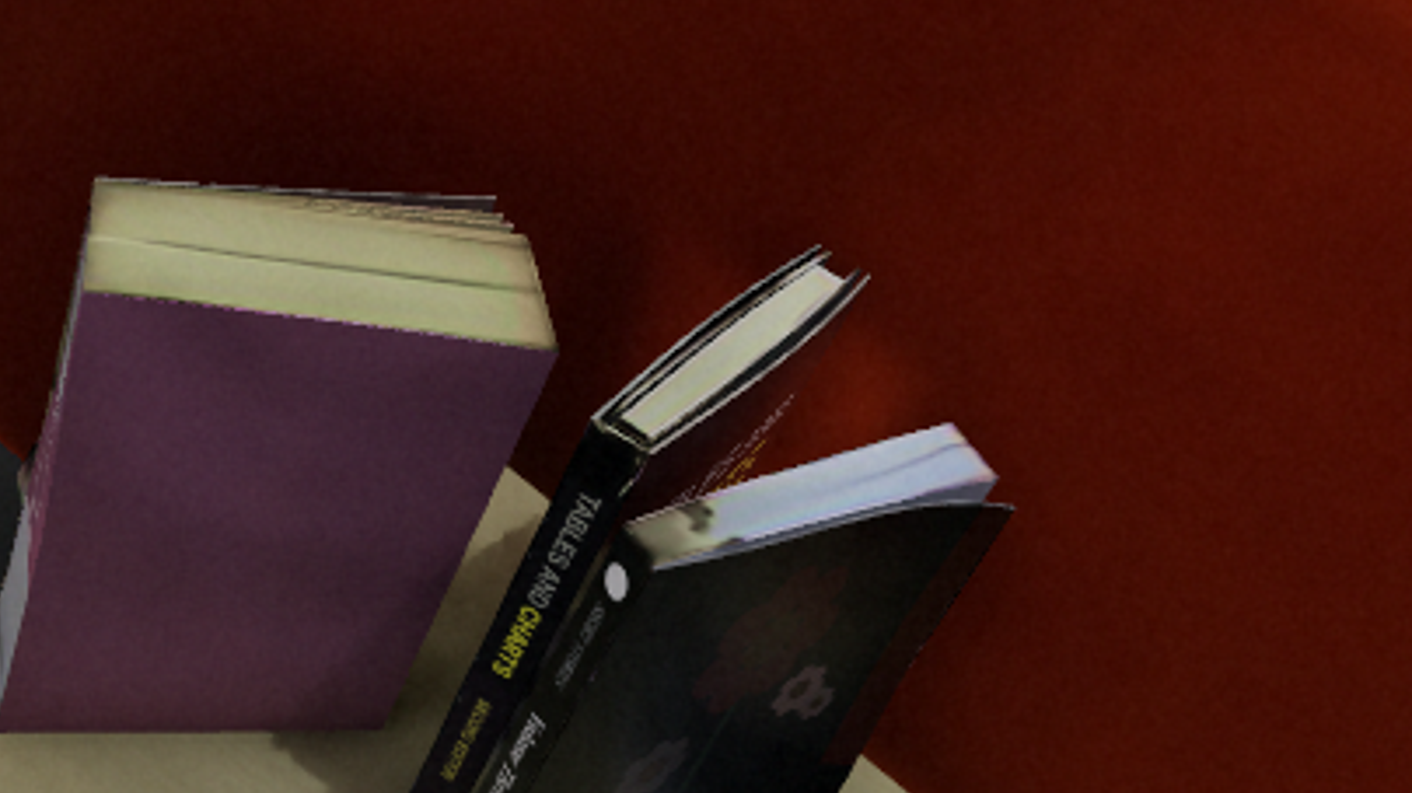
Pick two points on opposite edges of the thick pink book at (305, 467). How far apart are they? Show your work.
Real size ~ 14.4 cm
Opposite edges: (28, 454), (499, 477)
Apparent size = sqrt((499 - 28)**2 + (477 - 454)**2) = 472 px
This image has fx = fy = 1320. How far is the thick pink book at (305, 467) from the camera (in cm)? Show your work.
Depth = focal length * real size / apparent size = 1320 * 14.4 / 472 = 40.3 cm
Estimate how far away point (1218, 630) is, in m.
0.483
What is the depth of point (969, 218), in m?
0.471
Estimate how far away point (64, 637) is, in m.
0.418
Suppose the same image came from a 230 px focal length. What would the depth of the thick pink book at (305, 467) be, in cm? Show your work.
Depth = focal length * real size / apparent size = 230 * 14.4 / 472 = 7.0 cm
